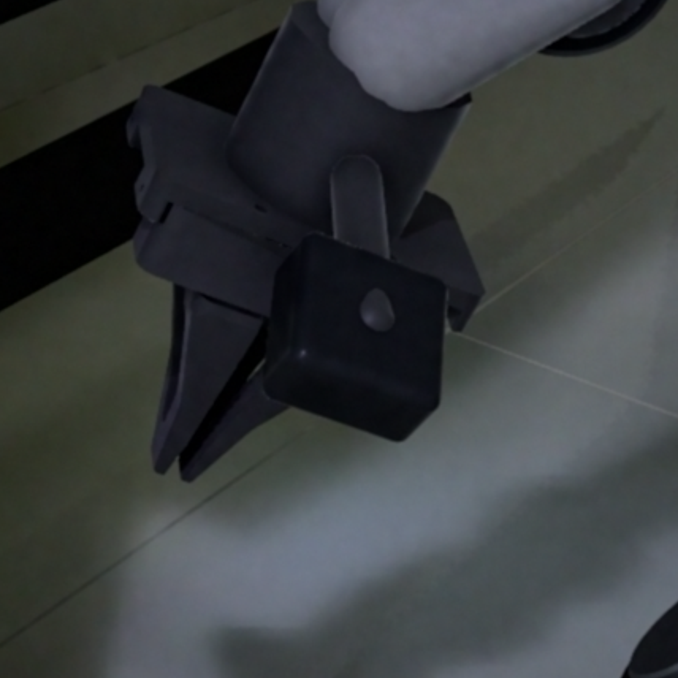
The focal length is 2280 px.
Input: I need the actual distance from the point at (178, 152) to the point at (415, 140), not the on-screen one.
a: 7cm
b: 5cm
Output: a
Input: I need the actual distance from the point at (346, 358) to the point at (192, 143), not the on-screen one.
a: 11cm
b: 6cm
c: 8cm
d: 4cm
Output: a
Input: I need the actual distance from the point at (152, 235) to the point at (143, 118), not the on-screen one.
a: 4cm
b: 1cm
c: 2cm
d: 9cm
Output: a
Input: Is the camera more than 100cm away from the point at (143, 118)?
a: No
b: Yes
Output: a
Input: Tell me the distance from the viewpoint to the point at (192, 143).
a: 36cm
b: 64cm
c: 11cm
d: 20cm
Output: b
Input: What's the depth of the point at (152, 235) in this frame?
a: 96cm
b: 62cm
Output: b
